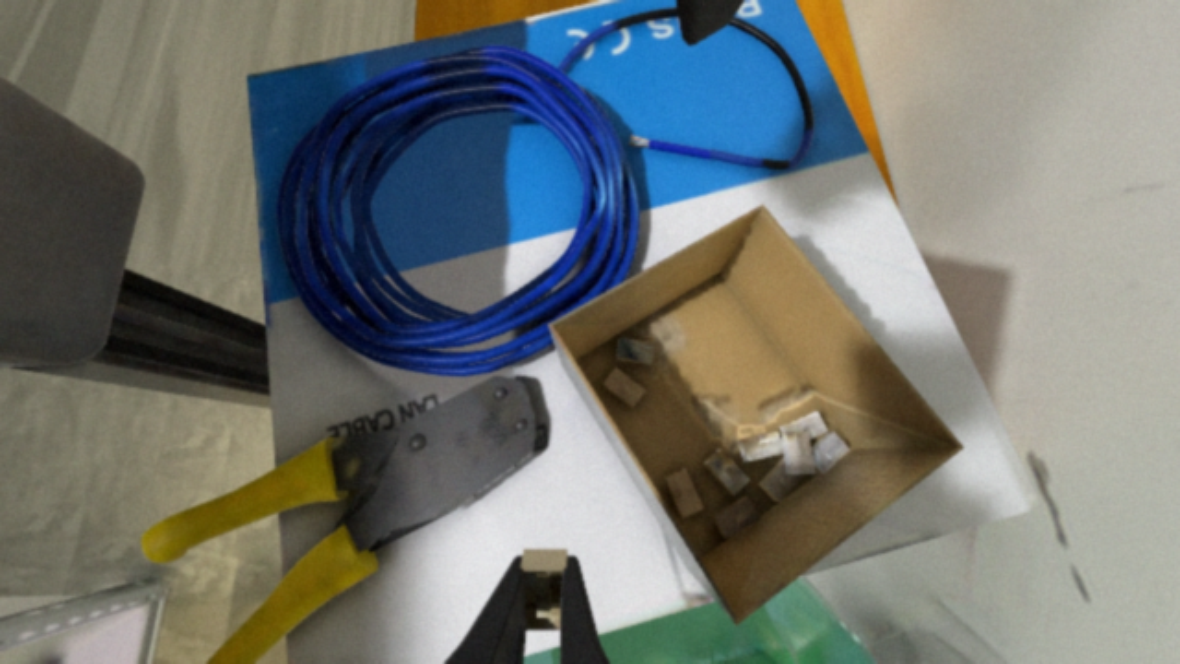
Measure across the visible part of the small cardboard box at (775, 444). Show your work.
Real size ≈ 13.4 cm
Edge pixels: (641, 273), (849, 538)
Apparent size = √((849 - 641)² + (538 - 273)²) = 337 px
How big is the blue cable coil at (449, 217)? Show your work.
Real size ≈ 21.2 cm
Edge pixels: (291, 281), (623, 148)
Apparent size = √((623 - 291)² + (281 - 148)²) = 358 px
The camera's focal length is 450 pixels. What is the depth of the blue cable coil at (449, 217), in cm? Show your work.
Depth = focal length · real size / apparent size = 450 · 21.2 / 358 = 26.6 cm
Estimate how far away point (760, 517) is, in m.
0.236
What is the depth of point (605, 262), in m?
0.269
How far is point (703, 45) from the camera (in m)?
0.325
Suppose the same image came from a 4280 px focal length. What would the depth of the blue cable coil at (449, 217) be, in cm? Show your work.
Depth = focal length · real size / apparent size = 4280 · 21.2 / 358 = 253.5 cm
